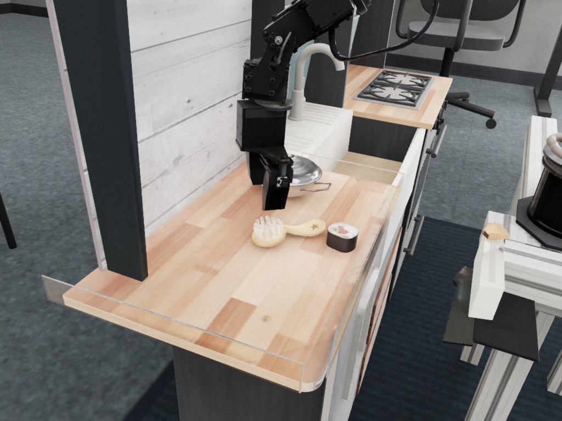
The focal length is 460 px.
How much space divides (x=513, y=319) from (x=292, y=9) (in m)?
0.36

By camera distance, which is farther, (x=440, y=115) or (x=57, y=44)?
(x=440, y=115)

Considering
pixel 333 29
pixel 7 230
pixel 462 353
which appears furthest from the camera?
pixel 7 230

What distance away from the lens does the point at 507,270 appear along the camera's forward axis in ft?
1.51

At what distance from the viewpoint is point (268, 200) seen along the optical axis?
48.4cm

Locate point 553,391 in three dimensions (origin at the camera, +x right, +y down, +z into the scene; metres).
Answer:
(0.613, 0.408, 1.027)

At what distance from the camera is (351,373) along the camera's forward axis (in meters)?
0.60

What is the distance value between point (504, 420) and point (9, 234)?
4.492 feet

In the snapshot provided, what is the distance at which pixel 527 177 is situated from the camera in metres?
0.61

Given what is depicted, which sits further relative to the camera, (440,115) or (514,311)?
(440,115)

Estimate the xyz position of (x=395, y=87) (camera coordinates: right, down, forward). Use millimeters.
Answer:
(277, -295, 1099)

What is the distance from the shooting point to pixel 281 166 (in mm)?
452

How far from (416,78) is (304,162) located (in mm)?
708

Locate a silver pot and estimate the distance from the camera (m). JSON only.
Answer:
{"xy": [292, 191], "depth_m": 0.608}

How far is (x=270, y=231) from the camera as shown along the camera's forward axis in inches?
21.14

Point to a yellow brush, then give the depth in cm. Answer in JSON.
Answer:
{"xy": [267, 235], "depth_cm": 51.8}

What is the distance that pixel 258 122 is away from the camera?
45.5 cm

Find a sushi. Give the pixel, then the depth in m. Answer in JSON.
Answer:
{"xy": [337, 233], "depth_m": 0.521}

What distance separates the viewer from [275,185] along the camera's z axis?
45.9 cm

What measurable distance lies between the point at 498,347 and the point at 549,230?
0.520 feet
